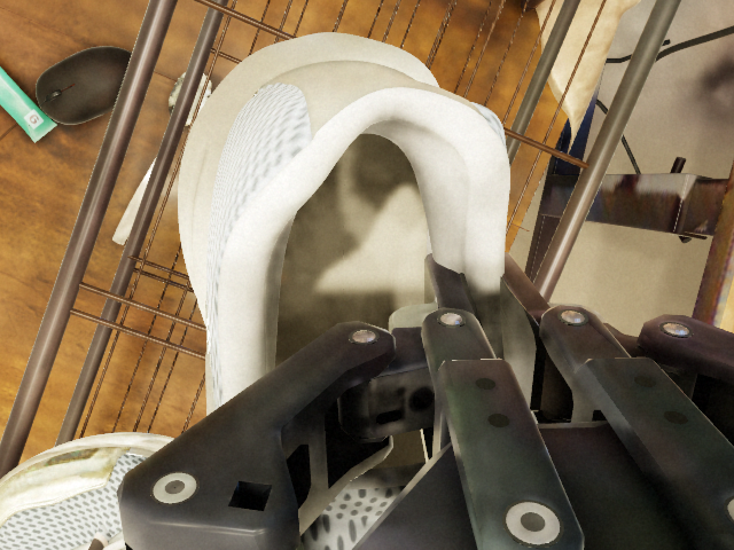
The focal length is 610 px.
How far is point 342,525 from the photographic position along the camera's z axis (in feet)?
0.450

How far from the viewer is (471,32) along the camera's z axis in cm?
68.8

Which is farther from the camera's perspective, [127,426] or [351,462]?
[127,426]

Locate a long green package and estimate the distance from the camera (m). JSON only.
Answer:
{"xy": [12, 102], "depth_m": 0.621}

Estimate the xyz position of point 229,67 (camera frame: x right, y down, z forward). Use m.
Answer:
(-0.149, -0.226, 0.659)

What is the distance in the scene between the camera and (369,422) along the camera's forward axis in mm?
119

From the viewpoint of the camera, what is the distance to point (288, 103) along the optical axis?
129mm

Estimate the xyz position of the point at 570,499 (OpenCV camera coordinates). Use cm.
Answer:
(2.7, 3.0, 8.3)

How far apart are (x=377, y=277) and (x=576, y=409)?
101 mm

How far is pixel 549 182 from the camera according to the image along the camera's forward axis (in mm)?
1284

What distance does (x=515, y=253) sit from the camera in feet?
5.126

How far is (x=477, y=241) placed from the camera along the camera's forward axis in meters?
0.143

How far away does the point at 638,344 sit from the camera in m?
0.124

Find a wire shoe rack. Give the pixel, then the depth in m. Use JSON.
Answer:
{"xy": [134, 101], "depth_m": 0.355}

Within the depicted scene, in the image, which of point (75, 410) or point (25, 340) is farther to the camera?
point (25, 340)

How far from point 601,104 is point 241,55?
113.4cm

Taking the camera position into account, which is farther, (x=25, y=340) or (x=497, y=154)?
(x=25, y=340)

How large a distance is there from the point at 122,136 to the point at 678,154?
5.110ft

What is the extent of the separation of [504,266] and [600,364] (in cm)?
5.3
